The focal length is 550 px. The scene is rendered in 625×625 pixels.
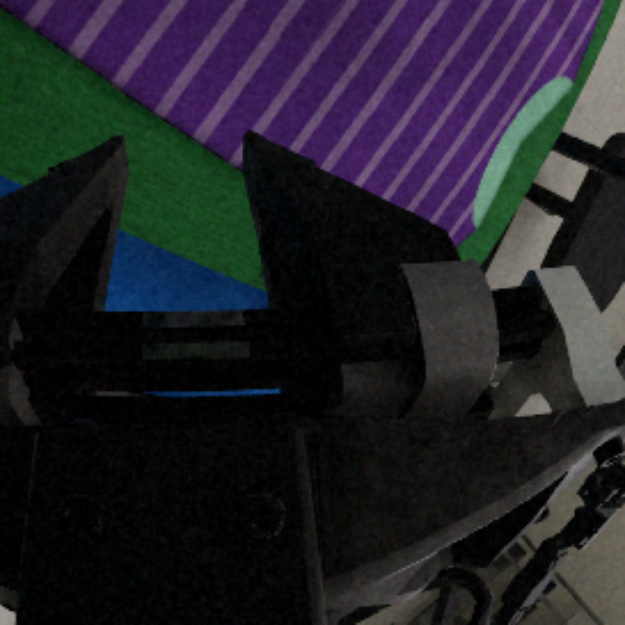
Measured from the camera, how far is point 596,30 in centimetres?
38.6

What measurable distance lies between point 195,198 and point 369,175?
0.112 meters

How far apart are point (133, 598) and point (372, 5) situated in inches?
11.90

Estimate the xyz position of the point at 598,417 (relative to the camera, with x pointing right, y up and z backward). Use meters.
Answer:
(0.046, -0.019, -0.081)

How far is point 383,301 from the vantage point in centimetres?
8.1

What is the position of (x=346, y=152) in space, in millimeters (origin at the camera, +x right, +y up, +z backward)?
(22, 93, -317)

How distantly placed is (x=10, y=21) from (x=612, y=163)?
0.526 m

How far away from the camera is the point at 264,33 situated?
0.822ft

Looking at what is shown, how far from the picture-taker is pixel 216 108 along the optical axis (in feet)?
0.859

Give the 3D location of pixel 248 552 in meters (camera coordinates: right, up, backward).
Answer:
(-0.005, -0.022, -0.047)

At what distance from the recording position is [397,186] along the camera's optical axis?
13.85 inches

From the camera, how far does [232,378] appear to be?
88 millimetres

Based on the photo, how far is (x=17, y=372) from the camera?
3.11 inches

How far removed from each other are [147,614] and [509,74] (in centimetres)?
39.3

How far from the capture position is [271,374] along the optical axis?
0.090 metres

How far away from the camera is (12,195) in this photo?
0.320ft

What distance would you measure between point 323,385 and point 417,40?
27.2cm

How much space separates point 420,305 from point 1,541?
6.2cm
